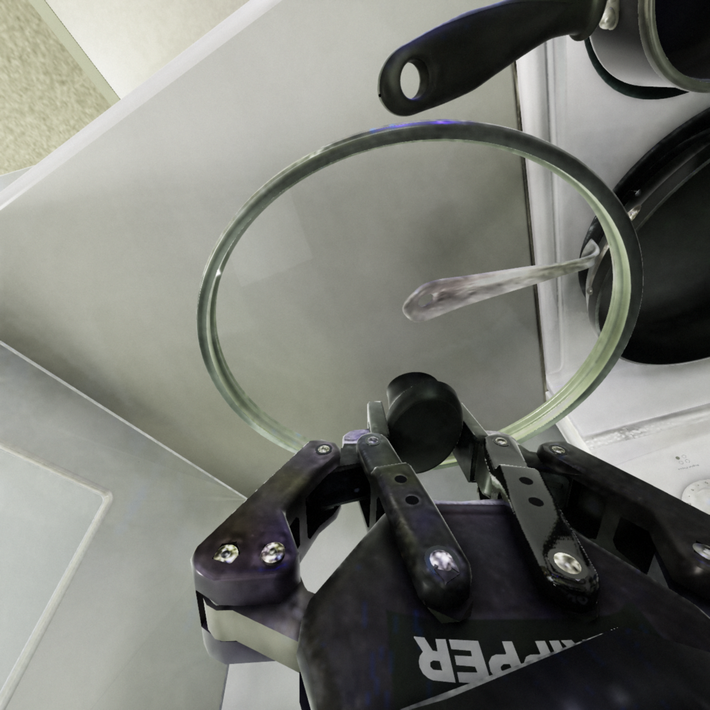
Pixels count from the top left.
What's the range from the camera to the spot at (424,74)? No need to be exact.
18 centimetres.
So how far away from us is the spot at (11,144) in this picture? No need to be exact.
102 centimetres.
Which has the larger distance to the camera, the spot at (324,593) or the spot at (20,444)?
The spot at (20,444).
